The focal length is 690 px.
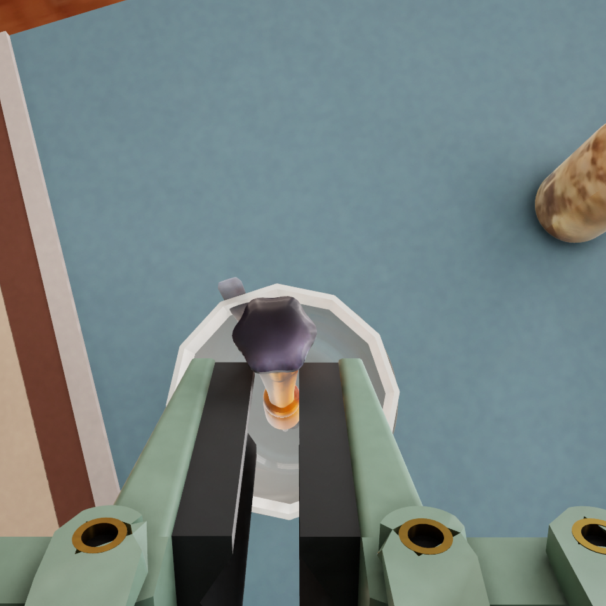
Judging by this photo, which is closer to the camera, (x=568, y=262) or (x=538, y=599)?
(x=538, y=599)

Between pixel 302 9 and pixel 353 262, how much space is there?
0.14 m

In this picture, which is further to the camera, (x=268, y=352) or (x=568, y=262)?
(x=568, y=262)

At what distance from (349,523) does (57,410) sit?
27.2 cm

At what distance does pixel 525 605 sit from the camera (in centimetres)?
7.5

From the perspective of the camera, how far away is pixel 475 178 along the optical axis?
0.35 m

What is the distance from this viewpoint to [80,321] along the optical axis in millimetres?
340

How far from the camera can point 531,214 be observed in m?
0.35

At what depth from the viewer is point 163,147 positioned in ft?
1.16

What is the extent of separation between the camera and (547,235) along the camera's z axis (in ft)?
1.14

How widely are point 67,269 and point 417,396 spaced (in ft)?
0.60

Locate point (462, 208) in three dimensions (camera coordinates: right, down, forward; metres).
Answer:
(0.081, -0.048, 0.350)

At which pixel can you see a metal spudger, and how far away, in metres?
(225,289), 0.180 metres

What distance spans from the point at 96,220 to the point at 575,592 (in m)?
0.31

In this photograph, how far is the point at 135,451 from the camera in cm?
33.1

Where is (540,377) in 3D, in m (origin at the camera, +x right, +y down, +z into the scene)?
(0.115, 0.036, 0.337)

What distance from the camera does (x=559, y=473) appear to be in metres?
0.33

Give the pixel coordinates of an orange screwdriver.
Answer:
[278, 321]

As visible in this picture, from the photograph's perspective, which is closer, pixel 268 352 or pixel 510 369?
pixel 268 352
